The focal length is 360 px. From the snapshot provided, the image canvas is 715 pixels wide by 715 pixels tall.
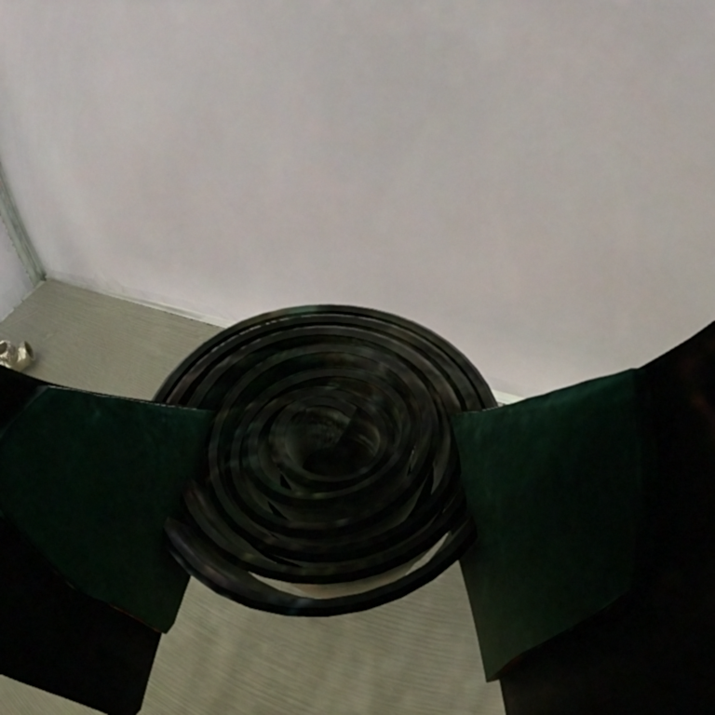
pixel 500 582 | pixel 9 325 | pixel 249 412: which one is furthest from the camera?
pixel 9 325

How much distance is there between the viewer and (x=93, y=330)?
1.019 ft

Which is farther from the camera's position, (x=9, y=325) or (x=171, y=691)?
(x=9, y=325)

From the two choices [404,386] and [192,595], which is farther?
[192,595]

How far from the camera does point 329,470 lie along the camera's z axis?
0.10 meters

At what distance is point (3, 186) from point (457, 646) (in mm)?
758

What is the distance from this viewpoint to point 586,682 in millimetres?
22

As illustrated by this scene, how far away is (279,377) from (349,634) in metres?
0.14

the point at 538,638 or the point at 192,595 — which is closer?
the point at 538,638

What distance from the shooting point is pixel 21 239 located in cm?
38.9

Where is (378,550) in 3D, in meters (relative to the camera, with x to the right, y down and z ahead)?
(0.004, 0.035, 0.058)

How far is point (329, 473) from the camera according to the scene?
9.4 centimetres

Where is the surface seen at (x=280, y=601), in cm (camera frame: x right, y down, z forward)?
(-1.2, 3.9, 4.7)

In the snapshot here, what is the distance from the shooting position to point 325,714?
4.37 inches

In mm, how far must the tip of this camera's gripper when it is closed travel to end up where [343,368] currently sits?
11

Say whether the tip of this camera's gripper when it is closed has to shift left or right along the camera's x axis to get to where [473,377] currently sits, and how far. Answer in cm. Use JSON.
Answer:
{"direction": "right", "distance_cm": 3.6}

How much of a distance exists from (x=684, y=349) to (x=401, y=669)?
0.19m

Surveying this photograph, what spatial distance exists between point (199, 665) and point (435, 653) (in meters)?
0.12

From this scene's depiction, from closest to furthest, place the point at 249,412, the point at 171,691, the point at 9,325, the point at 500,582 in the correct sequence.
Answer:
the point at 500,582
the point at 249,412
the point at 171,691
the point at 9,325

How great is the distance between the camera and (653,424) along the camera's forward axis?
0.072 feet

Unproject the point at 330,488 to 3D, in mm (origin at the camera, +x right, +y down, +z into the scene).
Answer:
(-5, 26, 68)

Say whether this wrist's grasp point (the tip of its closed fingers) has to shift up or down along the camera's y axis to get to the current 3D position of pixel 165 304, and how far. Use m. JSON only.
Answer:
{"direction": "up", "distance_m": 0.071}

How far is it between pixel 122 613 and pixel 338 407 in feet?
0.21

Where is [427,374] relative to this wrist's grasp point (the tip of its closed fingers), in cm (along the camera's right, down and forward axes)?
(2.4, -0.9, -0.2)

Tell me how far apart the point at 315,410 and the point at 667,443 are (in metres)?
0.07

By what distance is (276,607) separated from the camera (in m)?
0.05

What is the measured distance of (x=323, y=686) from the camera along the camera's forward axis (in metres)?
0.12
